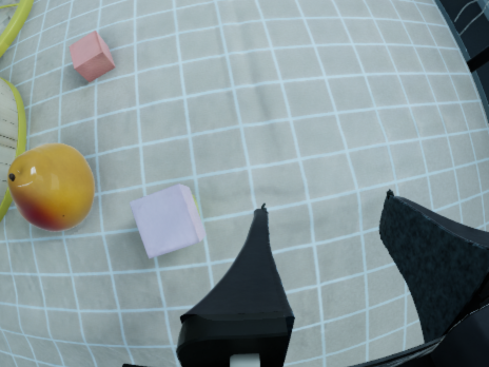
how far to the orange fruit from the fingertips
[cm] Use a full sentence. The straight-line distance between the gripper tips and the orange fruit is 18.6 cm.
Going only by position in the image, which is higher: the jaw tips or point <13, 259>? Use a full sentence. The jaw tips are higher in the image.
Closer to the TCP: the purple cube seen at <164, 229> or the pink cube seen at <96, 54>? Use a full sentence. Measured against the purple cube seen at <164, 229> and the pink cube seen at <96, 54>, the gripper tips sit closer to the purple cube.
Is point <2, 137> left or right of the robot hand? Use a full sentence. From the hand's current position, point <2, 137> is to the left.
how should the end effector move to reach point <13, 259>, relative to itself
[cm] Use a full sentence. Expressed in the hand's own frame, the displacement to point <13, 259> is 29.4 cm left, 12.4 cm down and 6.5 cm forward.
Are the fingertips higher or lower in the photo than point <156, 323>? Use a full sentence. The fingertips are higher in the photo.
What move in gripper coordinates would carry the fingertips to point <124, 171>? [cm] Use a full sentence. Move the gripper 14.4 cm left, 3.2 cm down and 11.8 cm forward.
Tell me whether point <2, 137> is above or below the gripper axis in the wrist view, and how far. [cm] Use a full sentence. Aligning the fingers with point <2, 137>, as seen in the wrist camera, takes a vertical move of 1.0 cm up.
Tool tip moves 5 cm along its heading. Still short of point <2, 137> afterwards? yep
